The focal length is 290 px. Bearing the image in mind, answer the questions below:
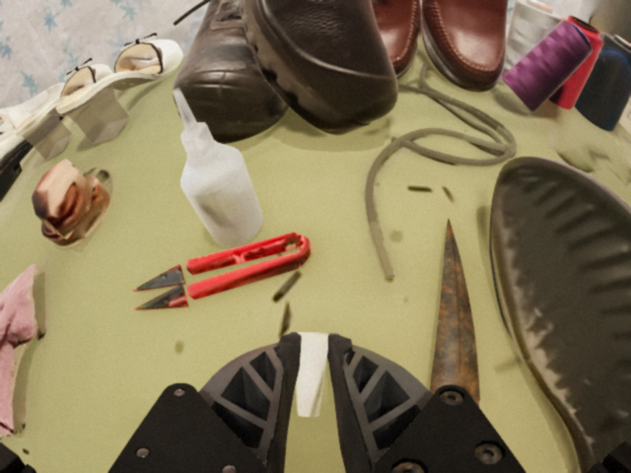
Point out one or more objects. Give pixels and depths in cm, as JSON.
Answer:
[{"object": "purple thread cone", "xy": [530, 89], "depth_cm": 19.1}, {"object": "red thread snips", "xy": [206, 262], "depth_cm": 15.8}, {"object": "small white tapered strip", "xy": [311, 391], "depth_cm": 10.0}, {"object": "large scissors", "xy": [456, 321], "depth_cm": 12.6}]

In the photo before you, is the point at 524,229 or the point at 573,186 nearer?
the point at 573,186

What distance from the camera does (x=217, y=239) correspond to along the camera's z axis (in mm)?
166

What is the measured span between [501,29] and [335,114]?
0.763 ft

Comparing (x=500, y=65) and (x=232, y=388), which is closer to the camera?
(x=232, y=388)

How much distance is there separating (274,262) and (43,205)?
7.45 inches

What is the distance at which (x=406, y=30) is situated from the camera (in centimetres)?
22.1

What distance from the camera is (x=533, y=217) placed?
11.0cm

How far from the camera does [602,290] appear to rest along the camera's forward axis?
72mm

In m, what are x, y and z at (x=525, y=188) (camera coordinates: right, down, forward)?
(0.103, -0.023, 0.116)

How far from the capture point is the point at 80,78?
0.35 m

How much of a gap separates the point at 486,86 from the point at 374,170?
0.567 ft

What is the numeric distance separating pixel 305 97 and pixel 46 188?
0.711 ft

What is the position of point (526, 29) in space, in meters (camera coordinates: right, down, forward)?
(0.211, -0.207, 0.183)

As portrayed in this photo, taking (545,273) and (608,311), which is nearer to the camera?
(608,311)

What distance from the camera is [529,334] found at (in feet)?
0.36

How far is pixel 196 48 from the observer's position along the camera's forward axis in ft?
0.64

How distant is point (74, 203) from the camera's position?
0.536 ft
